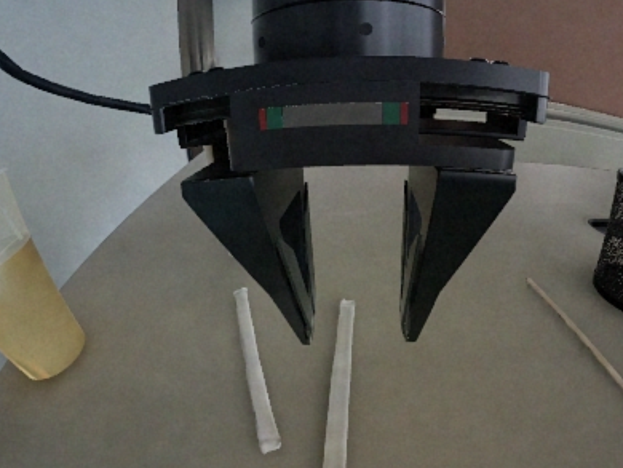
the spot at column 352, row 23 observed depth: 0.074 m.
farther item, the wrapped stirrer located at column 261, row 408 vs the spot at column 158, row 278: The spot at column 158, row 278.
the spot at column 387, row 51 distance from lens: 0.077 m.
point-to-point distance the spot at column 283, row 419–the wrapped stirrer located at column 261, row 408: 0.013 m.
the spot at column 285, row 16 vs the spot at column 227, row 337 nearer: The spot at column 285, row 16.
estimated depth of the spot at column 283, row 419: 0.160 m.
camera-to-spot at column 379, row 277 distance: 0.271 m.
